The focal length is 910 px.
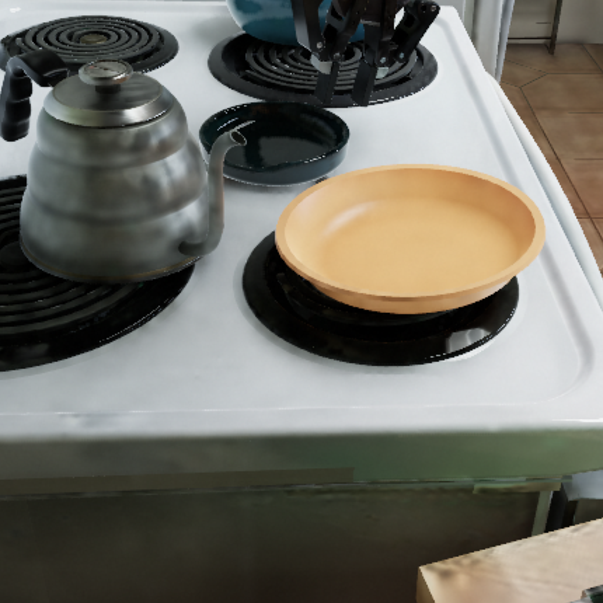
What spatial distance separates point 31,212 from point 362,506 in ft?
0.953

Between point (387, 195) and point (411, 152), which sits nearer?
point (387, 195)

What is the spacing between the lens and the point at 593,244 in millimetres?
2339

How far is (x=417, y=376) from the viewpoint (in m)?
0.554

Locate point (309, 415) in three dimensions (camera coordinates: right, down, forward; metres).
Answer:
(0.005, 0.064, 0.517)

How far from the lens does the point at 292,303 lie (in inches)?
25.40

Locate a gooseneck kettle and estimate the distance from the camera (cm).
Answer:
[154, 199], 59.9 cm

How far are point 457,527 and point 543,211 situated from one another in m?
0.271

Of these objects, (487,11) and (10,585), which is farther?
(487,11)

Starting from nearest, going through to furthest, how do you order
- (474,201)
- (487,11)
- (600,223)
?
(474,201)
(487,11)
(600,223)

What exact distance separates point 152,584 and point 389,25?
46.7 cm

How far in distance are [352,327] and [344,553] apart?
15.8 cm

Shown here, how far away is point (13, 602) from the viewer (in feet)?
1.889

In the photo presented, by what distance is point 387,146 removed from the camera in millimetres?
809

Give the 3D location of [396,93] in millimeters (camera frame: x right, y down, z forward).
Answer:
(94, -207, 893)

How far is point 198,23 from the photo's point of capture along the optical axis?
107.0cm

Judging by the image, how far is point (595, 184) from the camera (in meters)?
2.605

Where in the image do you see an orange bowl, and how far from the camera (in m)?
[474,225], 0.653 m

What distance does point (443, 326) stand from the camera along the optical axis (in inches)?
25.30
